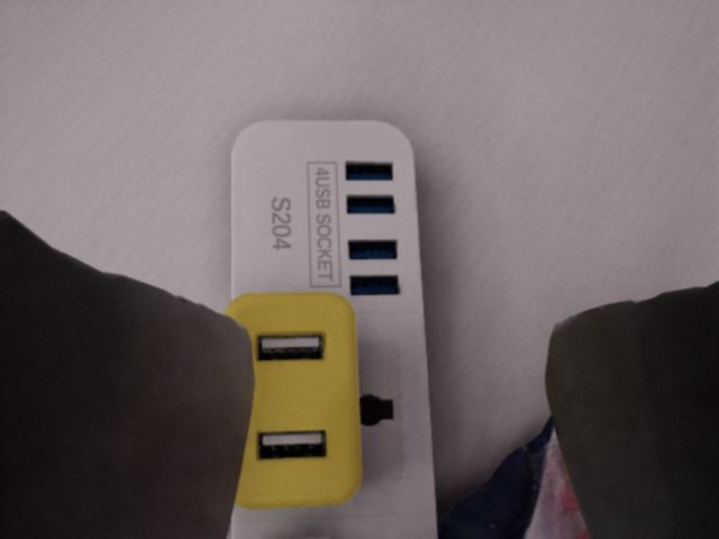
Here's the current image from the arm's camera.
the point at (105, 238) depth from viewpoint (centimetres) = 22.4
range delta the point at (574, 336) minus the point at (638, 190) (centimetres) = -15.8
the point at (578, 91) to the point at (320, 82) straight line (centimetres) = 8.6
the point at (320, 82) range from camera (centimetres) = 24.5
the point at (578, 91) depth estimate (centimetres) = 25.5
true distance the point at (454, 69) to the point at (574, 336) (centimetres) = 17.8
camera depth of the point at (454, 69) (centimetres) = 25.1
